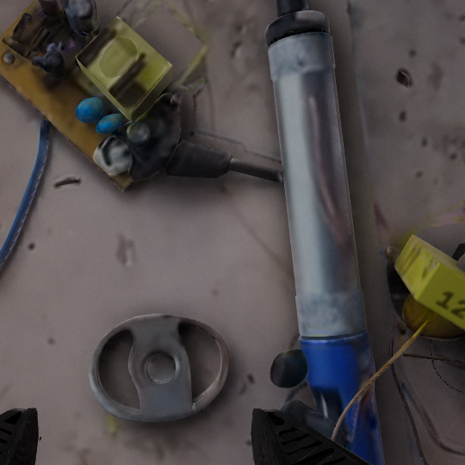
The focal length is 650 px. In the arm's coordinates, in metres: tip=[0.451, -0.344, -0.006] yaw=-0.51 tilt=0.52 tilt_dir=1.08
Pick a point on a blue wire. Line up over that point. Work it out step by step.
Blue wire: at (11, 241)
Spot straight below the gripper: (146, 385)
Error right in the picture ≈ -0.039 m
Error up in the picture ≈ 0.041 m
Picture right, in the arm's axes = (cos(yaw), sin(yaw)) = (cos(-0.51), sin(-0.51)) = (0.873, -0.488)
Picture up, in the arm's axes = (-sin(yaw), cos(yaw)) = (0.488, 0.873)
Move = error right × picture right + error up × picture up = -0.039 × (0.873, -0.488) + 0.041 × (0.488, 0.873) = (-0.014, 0.055) m
New position = tip + move = (0.451, -0.344) + (-0.014, 0.055) = (0.437, -0.289) m
Distance to move = √((-0.014)² + 0.055²) = 0.057 m
Lined up to begin with (within 0.02 m)? 0.057 ≥ 0.02, so no
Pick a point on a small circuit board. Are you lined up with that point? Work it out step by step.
Small circuit board: at (107, 71)
Spot straight below the gripper: (146, 385)
Error right in the picture ≈ -0.011 m
Error up in the picture ≈ 0.087 m
Picture right, in the arm's axes = (cos(yaw), sin(yaw)) = (cos(-0.51), sin(-0.51)) = (0.873, -0.488)
Picture up, in the arm's axes = (-sin(yaw), cos(yaw)) = (0.488, 0.873)
Move = error right × picture right + error up × picture up = -0.011 × (0.873, -0.488) + 0.087 × (0.488, 0.873) = (0.033, 0.081) m
New position = tip + move = (0.451, -0.344) + (0.033, 0.081) = (0.484, -0.263) m
Distance to move = √(0.033² + 0.081²) = 0.087 m
Lined up (within 0.02 m)? 0.087 ≥ 0.02, so no
